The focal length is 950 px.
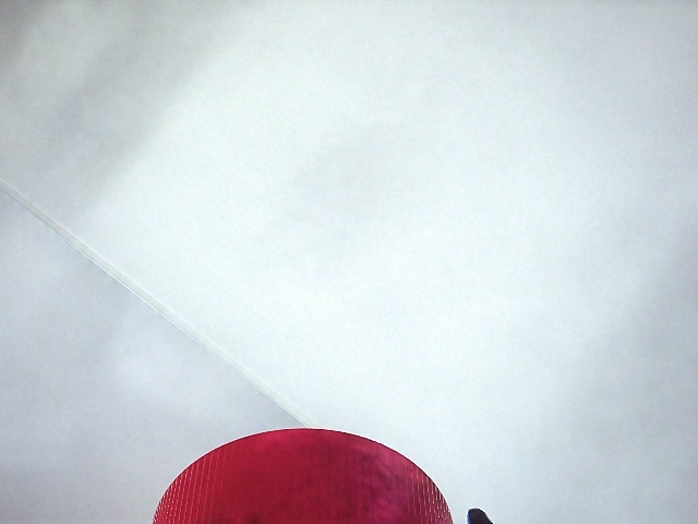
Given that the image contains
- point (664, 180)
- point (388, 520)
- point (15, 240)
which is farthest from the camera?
point (15, 240)

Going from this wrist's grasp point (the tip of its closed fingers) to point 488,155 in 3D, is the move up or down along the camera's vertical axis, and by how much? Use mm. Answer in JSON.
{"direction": "up", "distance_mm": 66}

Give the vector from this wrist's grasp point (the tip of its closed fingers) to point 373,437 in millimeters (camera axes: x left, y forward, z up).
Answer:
(-12, 194, -22)

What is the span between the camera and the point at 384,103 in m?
0.290

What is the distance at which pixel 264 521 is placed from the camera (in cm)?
8.2

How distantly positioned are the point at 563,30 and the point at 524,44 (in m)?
0.012

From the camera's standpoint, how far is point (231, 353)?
0.981 feet

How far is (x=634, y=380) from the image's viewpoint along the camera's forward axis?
0.291m

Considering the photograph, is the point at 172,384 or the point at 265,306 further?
the point at 172,384

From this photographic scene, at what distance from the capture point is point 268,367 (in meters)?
0.299

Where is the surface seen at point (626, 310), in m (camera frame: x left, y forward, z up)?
(-0.085, 0.290, -0.015)

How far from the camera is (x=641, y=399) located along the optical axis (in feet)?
0.957

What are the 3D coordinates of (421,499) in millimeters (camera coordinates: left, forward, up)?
(-7, 91, -23)

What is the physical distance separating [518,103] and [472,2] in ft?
0.109

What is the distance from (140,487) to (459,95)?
193 mm

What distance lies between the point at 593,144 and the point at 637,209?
0.024 m

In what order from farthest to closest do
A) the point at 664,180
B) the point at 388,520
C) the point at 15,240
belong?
1. the point at 15,240
2. the point at 664,180
3. the point at 388,520

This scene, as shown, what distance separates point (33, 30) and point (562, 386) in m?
0.197

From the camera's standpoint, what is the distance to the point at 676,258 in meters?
0.288

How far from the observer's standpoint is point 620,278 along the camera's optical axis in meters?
0.289

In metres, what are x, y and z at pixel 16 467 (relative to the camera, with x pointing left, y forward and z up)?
(0.128, 0.367, -0.079)

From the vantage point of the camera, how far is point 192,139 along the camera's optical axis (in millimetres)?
295

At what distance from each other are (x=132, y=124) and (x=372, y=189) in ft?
0.253

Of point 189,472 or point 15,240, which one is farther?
point 15,240

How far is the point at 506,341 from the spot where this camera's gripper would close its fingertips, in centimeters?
19.6

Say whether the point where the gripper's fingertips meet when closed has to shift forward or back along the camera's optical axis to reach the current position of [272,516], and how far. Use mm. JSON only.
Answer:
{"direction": "back", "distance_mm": 22}
